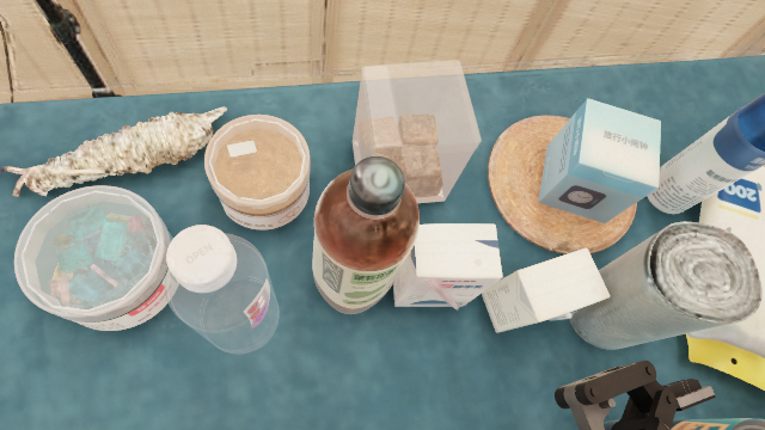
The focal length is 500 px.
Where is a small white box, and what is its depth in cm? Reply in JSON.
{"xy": [519, 296], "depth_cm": 38.3}
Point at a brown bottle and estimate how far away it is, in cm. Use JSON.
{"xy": [349, 256], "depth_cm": 29.2}
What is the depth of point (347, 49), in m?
1.18
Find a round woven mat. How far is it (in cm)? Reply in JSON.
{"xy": [524, 148], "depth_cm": 51.3}
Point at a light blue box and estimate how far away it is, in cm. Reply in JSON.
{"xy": [587, 172], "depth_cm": 42.3}
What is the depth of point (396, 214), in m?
0.28
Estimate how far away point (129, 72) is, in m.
1.16
